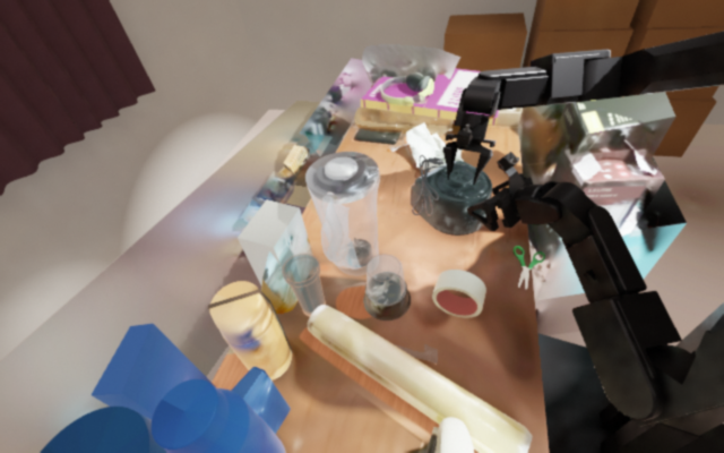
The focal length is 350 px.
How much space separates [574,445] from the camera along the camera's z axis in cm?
110.4

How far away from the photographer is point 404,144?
1.166 meters

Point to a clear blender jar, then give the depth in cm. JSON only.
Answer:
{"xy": [338, 180], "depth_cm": 64.5}

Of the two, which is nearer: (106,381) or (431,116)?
(106,381)

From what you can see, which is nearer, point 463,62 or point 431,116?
point 431,116

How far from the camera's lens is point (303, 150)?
2.023 meters

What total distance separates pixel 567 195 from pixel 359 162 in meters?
0.377

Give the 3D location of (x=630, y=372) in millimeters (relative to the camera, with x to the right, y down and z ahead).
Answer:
(381, 206, 499)

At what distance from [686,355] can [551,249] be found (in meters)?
0.692

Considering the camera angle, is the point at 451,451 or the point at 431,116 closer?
the point at 451,451

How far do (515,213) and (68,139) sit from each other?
207.2cm

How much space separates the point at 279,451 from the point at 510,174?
0.618 metres

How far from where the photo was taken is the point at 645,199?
1008 millimetres

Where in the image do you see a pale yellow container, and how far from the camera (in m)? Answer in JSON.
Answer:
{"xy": [270, 357], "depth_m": 0.597}

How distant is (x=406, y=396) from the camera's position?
0.566 meters

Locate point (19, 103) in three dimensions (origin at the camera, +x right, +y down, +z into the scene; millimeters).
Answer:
(-1455, -522, 1495)

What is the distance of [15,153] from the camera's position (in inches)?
58.98

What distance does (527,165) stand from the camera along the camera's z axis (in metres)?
1.284

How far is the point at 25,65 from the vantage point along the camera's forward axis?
150.1cm

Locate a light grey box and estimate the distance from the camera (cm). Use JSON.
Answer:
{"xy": [287, 224], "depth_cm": 69.0}
